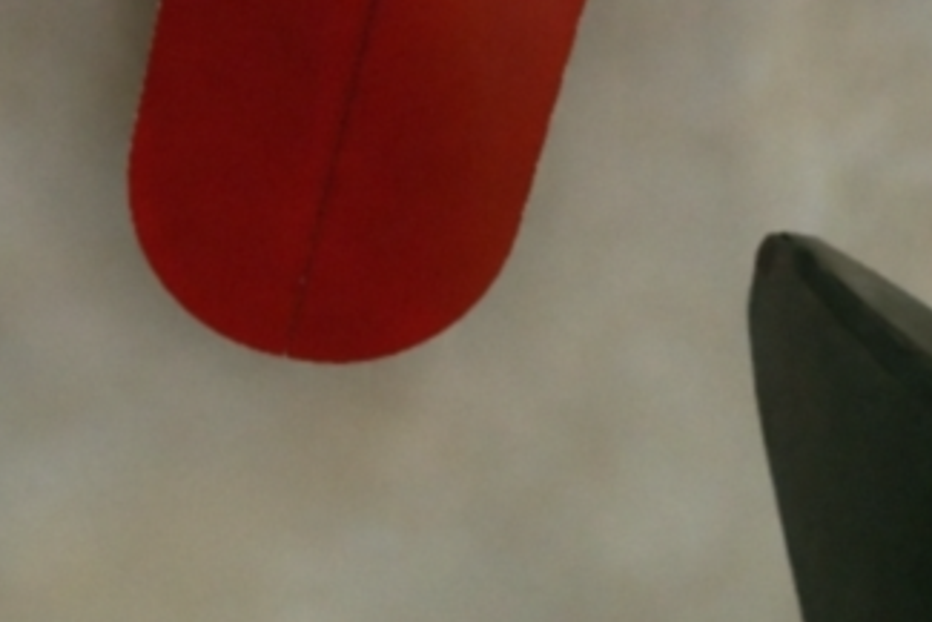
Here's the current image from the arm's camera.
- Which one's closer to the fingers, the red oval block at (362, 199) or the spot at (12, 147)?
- the red oval block at (362, 199)
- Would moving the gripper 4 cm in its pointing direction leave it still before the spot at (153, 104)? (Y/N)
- N
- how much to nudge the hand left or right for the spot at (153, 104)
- 1.9 cm to the left
